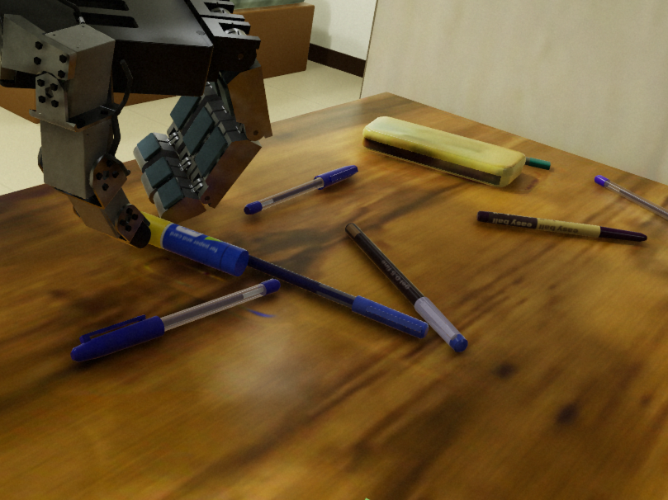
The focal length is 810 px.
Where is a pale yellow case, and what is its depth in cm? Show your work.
Location: (417, 148)
Endpoints: (363, 130), (520, 172)
Size in pixels = √((520 - 363)² + (172 - 130)²) = 163 px
Real size ≈ 15.1 cm
Distance from the camera = focal length × real size / size in pixels = 810 × 15.1 / 163 = 75.0 cm
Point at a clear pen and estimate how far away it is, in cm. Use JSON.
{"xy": [249, 294], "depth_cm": 49.9}
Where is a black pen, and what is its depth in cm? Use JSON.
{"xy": [398, 280], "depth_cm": 53.9}
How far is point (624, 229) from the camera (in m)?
0.69
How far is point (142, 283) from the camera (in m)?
0.51
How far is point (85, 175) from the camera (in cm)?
44.9
